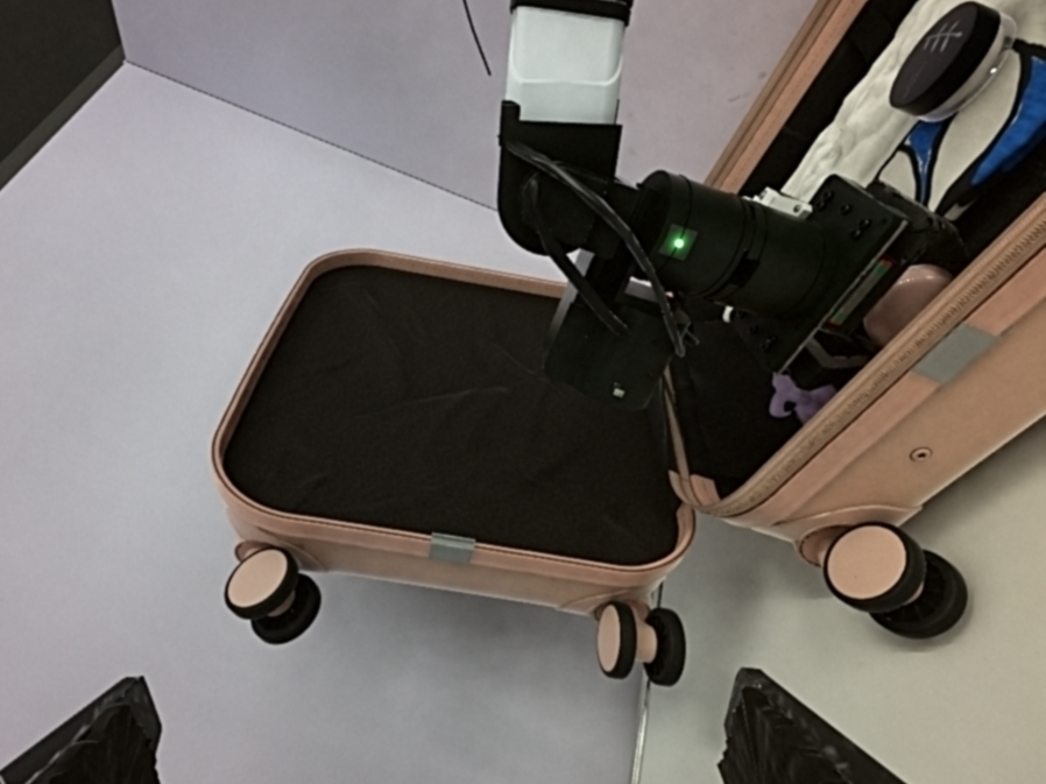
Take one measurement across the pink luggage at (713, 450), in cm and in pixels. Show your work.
True size: about 51.0 cm
Endpoints: (219, 491), (1029, 425)
Size in pixels = sqrt((1029 - 219)^2 + (491 - 425)^2) = 813 px
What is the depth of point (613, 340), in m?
0.335
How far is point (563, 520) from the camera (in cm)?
49.4
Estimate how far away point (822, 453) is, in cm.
34.0
